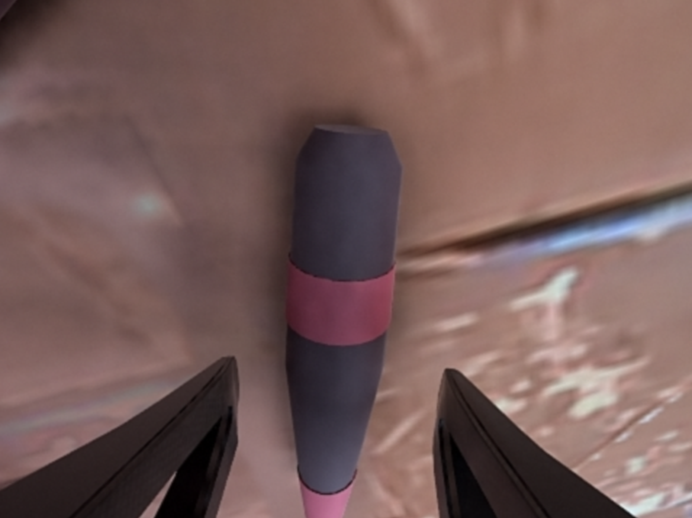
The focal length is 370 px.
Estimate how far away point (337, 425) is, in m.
0.10
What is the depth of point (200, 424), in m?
0.07
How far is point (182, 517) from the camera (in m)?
0.08
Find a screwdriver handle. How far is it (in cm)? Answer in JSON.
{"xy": [338, 274], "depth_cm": 8.1}
